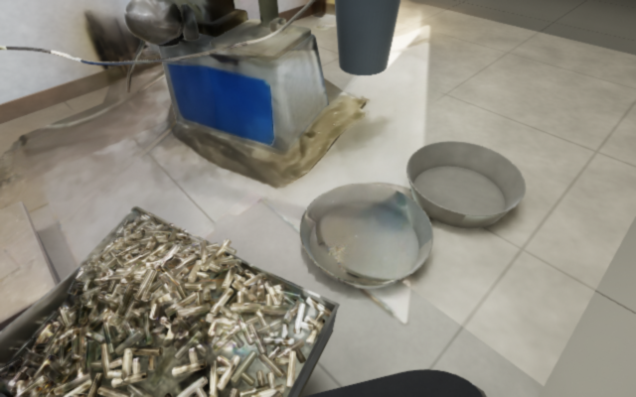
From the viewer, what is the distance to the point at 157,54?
5.914 feet

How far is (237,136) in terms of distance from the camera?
1302 mm

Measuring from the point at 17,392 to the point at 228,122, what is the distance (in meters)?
0.936

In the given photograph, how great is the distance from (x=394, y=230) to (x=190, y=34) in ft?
2.868

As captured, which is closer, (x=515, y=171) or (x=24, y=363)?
(x=24, y=363)

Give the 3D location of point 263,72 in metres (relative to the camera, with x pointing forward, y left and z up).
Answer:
(1.084, 0.162, 0.376)

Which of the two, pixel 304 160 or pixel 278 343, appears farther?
pixel 304 160

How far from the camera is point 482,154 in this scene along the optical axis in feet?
3.861

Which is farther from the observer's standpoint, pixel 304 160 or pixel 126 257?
pixel 304 160

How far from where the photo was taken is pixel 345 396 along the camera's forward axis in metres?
0.221

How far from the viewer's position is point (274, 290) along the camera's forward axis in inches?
23.95

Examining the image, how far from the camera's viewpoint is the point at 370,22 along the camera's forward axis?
1.542 metres

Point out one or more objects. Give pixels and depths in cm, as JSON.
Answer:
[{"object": "black bin", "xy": [13, 342], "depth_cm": 59.3}, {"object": "small metal cylinders", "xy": [230, 334], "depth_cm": 53.5}, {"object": "grey round tray", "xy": [384, 237], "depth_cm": 101.6}, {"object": "round pan", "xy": [470, 191], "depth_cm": 114.2}]

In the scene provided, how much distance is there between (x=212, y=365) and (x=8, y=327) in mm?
351

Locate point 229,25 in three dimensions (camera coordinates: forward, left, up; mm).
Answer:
(1192, 292, 570)

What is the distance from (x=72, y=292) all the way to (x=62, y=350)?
0.369ft

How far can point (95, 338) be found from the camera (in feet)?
1.781

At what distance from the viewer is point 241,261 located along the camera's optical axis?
2.144 ft
